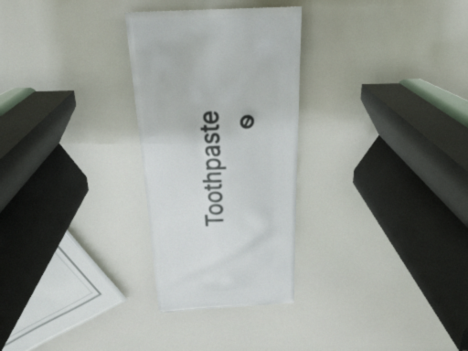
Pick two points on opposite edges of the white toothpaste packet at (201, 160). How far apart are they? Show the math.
Physical size ≈ 3.9 cm
Endpoints: (142, 162), (297, 157)
Size in the image = √((297 − 142)² + (162 − 157)²) = 155 px
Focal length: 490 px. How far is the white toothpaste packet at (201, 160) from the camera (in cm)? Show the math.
Distance = focal length × physical size / size in the image = 490 × 3.9 / 155 = 12.3 cm
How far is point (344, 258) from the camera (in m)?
0.140
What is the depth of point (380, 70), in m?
0.118
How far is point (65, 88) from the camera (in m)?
0.117
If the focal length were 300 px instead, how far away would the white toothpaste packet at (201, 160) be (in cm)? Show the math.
Distance = focal length × physical size / size in the image = 300 × 3.9 / 155 = 7.5 cm
